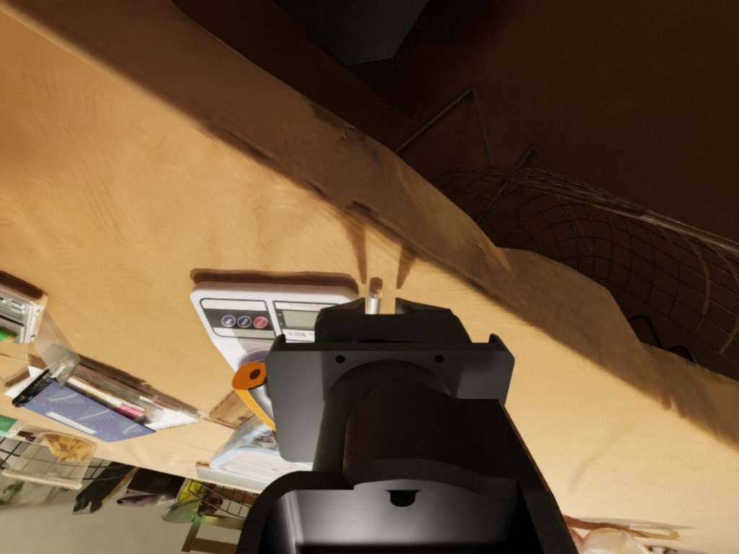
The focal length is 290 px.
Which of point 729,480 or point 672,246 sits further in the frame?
point 729,480

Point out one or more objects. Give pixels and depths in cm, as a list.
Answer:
- silver pocket scale (44, 348): 32.1 cm

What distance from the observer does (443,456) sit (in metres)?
0.072

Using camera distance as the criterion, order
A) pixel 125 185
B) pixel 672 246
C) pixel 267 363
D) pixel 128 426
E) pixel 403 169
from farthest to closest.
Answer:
pixel 128 426
pixel 672 246
pixel 403 169
pixel 125 185
pixel 267 363

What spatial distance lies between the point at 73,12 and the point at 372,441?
243mm

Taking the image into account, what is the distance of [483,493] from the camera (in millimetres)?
71

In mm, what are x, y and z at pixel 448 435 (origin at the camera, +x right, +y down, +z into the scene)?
(22, 44, 79)

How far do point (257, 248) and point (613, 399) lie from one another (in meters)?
0.392

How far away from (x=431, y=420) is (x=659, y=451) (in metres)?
0.529

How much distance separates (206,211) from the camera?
7.56 inches

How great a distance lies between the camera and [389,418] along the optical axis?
8.1cm

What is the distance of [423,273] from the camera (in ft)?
0.689

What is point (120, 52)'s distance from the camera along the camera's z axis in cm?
14.7

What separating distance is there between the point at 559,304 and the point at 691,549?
4.293 ft

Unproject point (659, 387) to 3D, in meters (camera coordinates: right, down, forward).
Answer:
(0.336, 0.128, 0.330)

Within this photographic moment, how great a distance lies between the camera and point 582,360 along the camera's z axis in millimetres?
265

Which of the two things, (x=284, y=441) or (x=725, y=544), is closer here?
(x=284, y=441)

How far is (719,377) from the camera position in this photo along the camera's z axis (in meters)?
0.509
